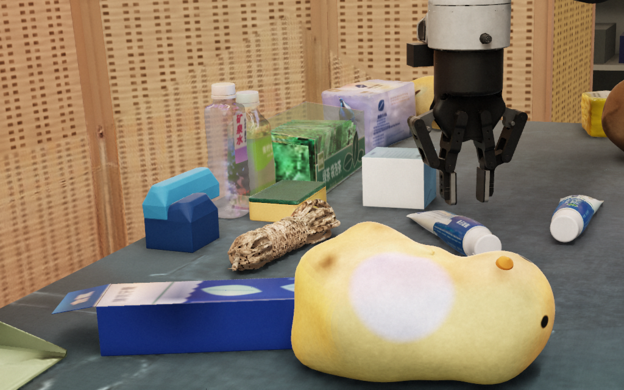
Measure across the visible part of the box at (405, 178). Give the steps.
Real span ≈ 10.6 cm
Edges: (362, 177), (436, 179)
Span in the image = √((436 − 362)² + (179 − 177)²) = 74 px
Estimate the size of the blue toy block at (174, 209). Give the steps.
Real span ≈ 9.1 cm
Edges: (143, 209), (218, 209)
Span in the image = 218 − 143 = 75 px
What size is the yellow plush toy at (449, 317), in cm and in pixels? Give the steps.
Real span ≈ 20.0 cm
Edges: (294, 286), (549, 337)
Span in the image = √((549 − 294)² + (337 − 286)²) = 260 px
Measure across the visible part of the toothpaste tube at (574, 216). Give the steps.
Real span ≈ 4.1 cm
Edges: (558, 205), (587, 225)
Span in the image = √((587 − 558)² + (225 − 205)²) = 35 px
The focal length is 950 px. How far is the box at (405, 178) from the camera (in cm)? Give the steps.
Depth = focal length × real span / span in the image = 950 × 10.6 / 74 = 136.1 cm
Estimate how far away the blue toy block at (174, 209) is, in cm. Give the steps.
Depth = focal length × real span / span in the image = 950 × 9.1 / 75 = 115.3 cm
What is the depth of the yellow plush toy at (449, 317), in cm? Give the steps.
Depth = focal length × real span / span in the image = 950 × 20.0 / 260 = 73.1 cm
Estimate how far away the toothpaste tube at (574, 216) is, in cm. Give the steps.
Depth = focal length × real span / span in the image = 950 × 4.1 / 35 = 111.3 cm
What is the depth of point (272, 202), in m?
1.210
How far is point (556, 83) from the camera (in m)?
2.084
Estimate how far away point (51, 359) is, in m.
0.817
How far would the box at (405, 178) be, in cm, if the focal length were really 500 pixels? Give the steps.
Depth = focal length × real span / span in the image = 500 × 10.6 / 74 = 71.6 cm
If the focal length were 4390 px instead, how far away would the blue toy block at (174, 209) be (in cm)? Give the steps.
Depth = focal length × real span / span in the image = 4390 × 9.1 / 75 = 532.7 cm
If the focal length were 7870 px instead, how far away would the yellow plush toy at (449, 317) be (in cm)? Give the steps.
Depth = focal length × real span / span in the image = 7870 × 20.0 / 260 = 605.4 cm
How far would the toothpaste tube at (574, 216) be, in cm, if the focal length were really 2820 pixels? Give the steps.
Depth = focal length × real span / span in the image = 2820 × 4.1 / 35 = 330.3 cm
